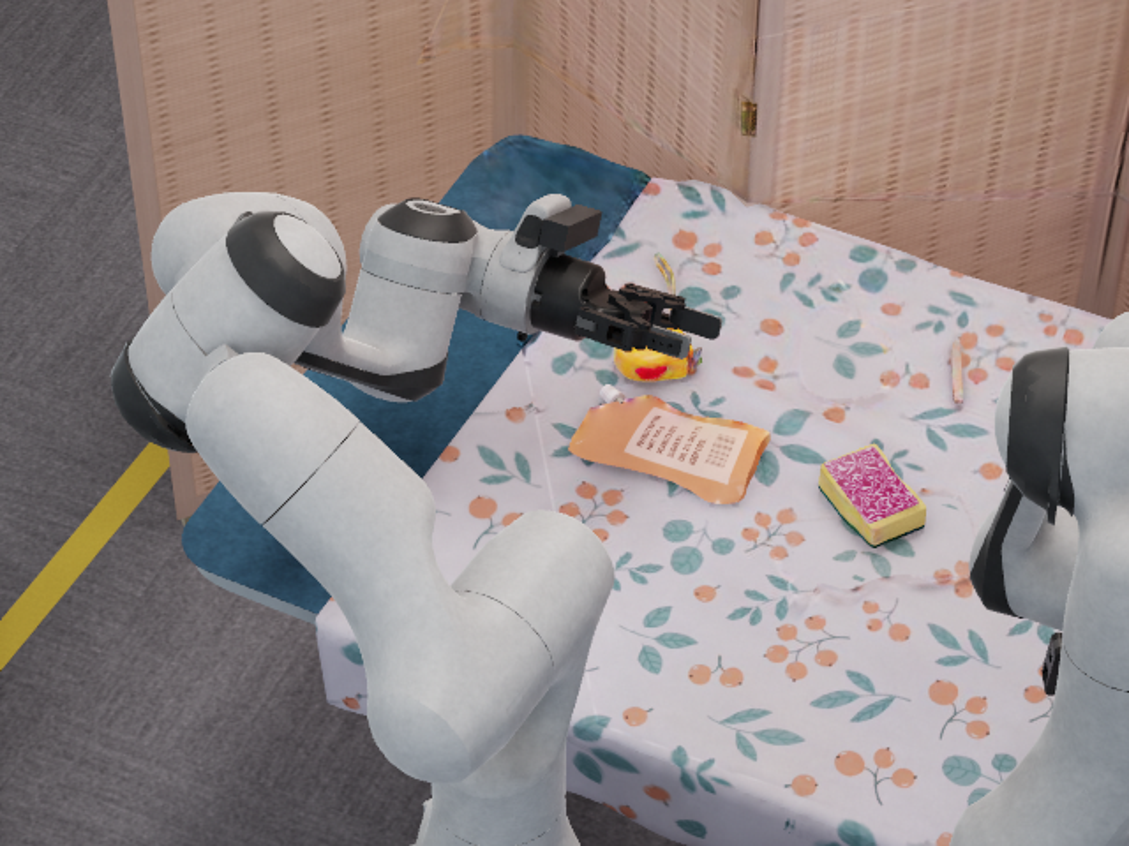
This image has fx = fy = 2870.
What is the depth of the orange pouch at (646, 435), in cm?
298.3
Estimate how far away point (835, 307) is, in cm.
299.4
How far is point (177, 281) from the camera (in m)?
2.31
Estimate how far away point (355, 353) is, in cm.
253.1
